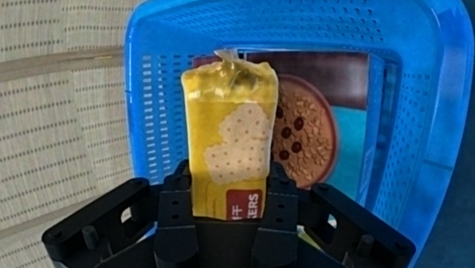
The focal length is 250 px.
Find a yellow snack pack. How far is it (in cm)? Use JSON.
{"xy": [240, 91], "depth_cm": 10.8}
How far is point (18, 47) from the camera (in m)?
0.484
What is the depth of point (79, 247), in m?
0.073
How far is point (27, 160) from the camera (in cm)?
59.3
